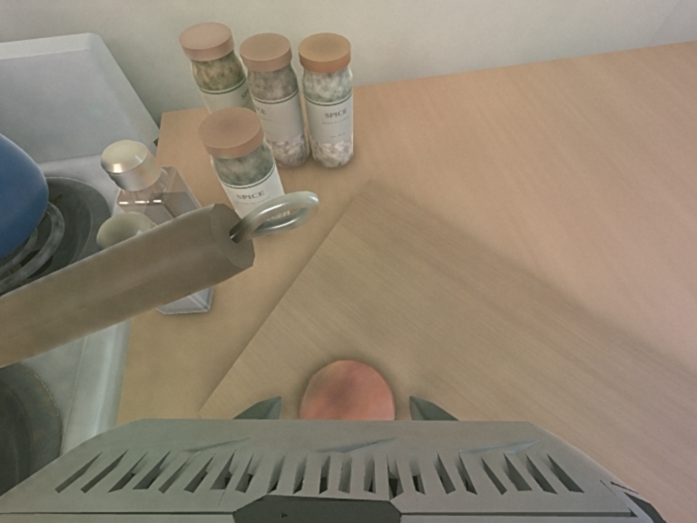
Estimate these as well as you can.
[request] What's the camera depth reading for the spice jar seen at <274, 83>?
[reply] 27.4 centimeters
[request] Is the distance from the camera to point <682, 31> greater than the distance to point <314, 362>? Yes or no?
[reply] Yes
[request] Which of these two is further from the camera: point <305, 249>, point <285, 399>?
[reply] Point <305, 249>
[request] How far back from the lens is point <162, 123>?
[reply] 40.1 centimeters
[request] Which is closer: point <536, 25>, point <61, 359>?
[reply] Point <61, 359>
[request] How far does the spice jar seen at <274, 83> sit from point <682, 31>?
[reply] 61.1 centimeters
